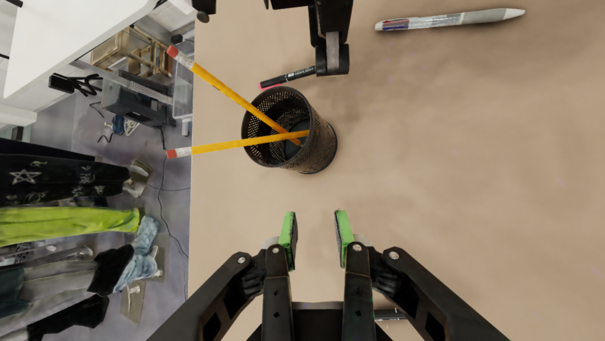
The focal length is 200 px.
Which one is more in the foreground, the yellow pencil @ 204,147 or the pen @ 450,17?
the yellow pencil
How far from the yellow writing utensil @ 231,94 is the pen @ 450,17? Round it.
0.25 meters
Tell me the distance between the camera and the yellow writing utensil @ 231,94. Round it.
0.18 meters
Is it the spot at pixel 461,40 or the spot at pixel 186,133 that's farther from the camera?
the spot at pixel 186,133
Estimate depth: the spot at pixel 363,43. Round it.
0.26 meters
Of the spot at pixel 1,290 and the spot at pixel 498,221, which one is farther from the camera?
the spot at pixel 1,290
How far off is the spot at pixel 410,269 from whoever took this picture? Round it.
0.09 meters
